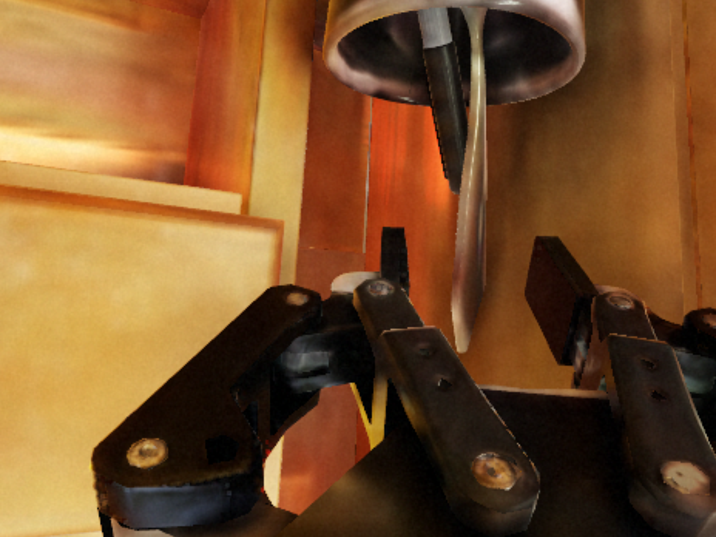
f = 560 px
Please tell me the depth of the metal spoon at (x=468, y=226) as seen from the camera. (Unit: m) Roughly is fine. Tell me briefly. -> Estimated at 0.22 metres.
Is point (x=567, y=293) in front of the dark rod at (x=448, y=68), as seen from the camera? (Y/N) -> Y
What's the camera's distance to point (x=218, y=409) (m)? Roughly is fine. Tell me briefly. -> 0.09 metres.
What's the distance to point (x=131, y=437) from the camera position (m)? Roughly is fine. Tell me briefly. -> It's roughly 0.08 metres from the lens.
the depth at point (x=164, y=238) (m)? Roughly is fine. Tell me briefly. -> It's 0.15 metres away.
Is point (x=145, y=506) at less than 0.18 metres from the camera? (Y/N) -> Y
quick q: point (x=37, y=472) farther from cam than point (x=479, y=494)? (Y/N) -> Y
Calculate the distance from the dark rod at (x=448, y=68) to the metal spoon at (x=468, y=226). (Unit: m) Roughly is fine. Tell me briefly. -> Around 0.06 metres.
